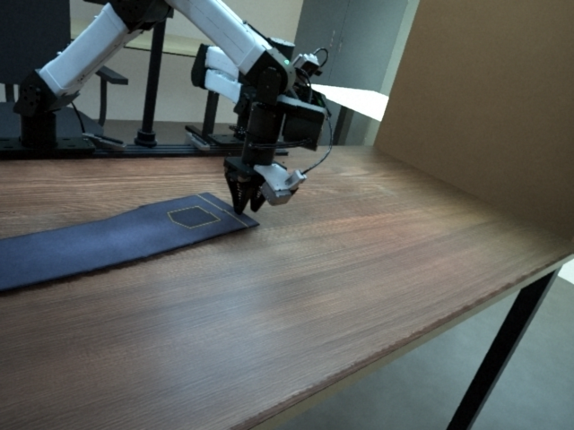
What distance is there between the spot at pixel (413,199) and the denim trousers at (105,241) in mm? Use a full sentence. The direct distance between the spot at pixel (413,199) and the denim trousers at (105,241) works out to 804 millimetres.
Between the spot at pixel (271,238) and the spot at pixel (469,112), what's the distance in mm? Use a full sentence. The direct distance between the spot at pixel (271,238) and the spot at pixel (469,112) works out to 855 millimetres.
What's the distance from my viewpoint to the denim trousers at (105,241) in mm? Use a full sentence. Relative to the camera, the denim trousers at (105,241) sit at a depth of 663 millimetres.
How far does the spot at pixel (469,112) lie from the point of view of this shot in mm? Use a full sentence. The estimated depth of the spot at pixel (469,112) from the camera is 1346 millimetres.
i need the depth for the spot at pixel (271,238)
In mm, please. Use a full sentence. From the lens, the spot at pixel (271,238) is about 811 millimetres away.
